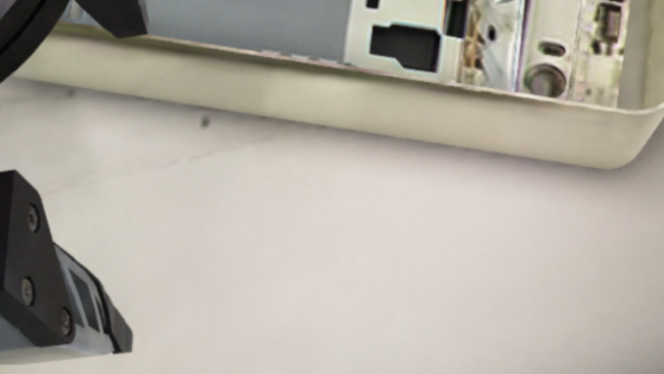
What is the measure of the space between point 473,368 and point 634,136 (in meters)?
0.073

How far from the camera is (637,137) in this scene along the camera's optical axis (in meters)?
0.593

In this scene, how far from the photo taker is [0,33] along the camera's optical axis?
1.367ft

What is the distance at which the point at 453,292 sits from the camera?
59.4 cm

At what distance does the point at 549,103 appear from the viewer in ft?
1.894

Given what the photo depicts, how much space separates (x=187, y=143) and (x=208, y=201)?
0.059ft

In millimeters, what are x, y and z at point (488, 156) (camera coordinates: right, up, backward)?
(42, 8, -613)

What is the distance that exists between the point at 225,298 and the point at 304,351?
0.025m

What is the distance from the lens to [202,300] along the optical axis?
23.09 inches

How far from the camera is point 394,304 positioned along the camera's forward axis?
1.938 feet

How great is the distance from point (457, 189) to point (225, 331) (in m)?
0.074

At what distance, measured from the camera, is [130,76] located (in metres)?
0.597

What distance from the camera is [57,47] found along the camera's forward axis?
0.587 meters

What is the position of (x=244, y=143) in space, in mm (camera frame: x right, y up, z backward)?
(-23, 12, -608)
